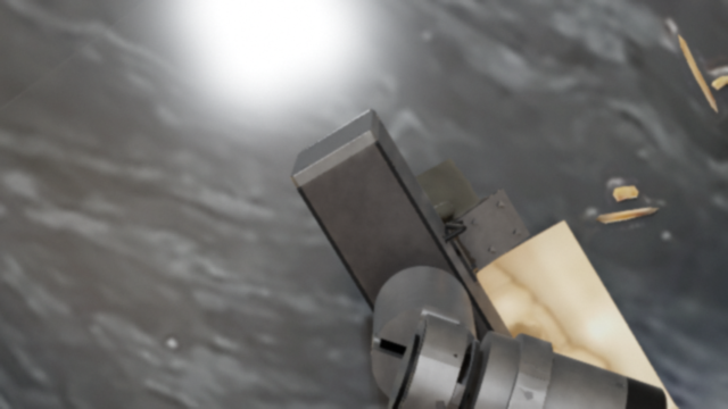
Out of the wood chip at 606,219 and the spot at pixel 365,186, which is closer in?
the spot at pixel 365,186

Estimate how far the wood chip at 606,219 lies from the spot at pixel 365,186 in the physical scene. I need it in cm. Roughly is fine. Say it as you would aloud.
thirty-one centimetres

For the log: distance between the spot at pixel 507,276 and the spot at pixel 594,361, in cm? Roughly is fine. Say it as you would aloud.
seven centimetres

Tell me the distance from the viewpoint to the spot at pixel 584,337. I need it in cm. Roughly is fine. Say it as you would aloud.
one hundred eleven centimetres

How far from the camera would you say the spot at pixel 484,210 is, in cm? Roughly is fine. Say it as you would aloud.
ninety-four centimetres

